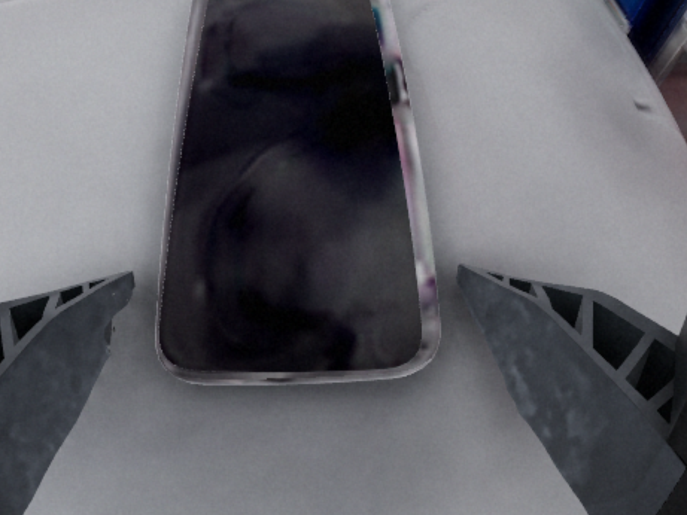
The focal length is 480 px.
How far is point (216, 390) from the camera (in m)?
0.113
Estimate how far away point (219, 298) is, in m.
0.113
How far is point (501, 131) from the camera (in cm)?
14.8
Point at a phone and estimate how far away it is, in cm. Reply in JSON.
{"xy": [330, 134], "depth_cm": 13.5}
